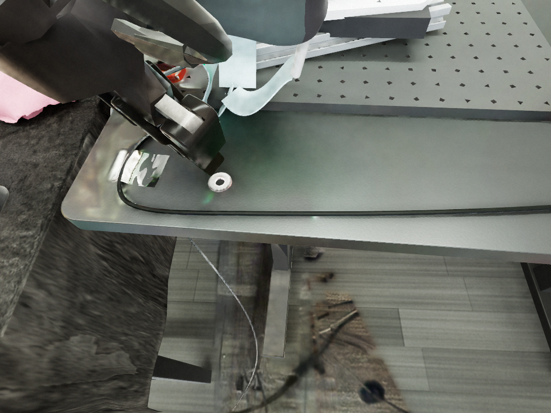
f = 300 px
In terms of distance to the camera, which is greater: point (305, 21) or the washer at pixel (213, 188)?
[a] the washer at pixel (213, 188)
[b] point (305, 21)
a
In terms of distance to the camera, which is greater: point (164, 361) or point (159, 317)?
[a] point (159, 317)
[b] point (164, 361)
b
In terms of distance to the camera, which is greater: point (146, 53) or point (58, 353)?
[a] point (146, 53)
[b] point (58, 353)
b
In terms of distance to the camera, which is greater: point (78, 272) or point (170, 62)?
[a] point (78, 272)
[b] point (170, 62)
a
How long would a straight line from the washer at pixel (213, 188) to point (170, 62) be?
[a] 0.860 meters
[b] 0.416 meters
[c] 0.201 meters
c
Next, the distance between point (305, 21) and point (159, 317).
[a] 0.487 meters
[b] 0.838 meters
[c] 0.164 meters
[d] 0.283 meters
a
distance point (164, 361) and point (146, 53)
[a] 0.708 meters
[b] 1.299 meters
a
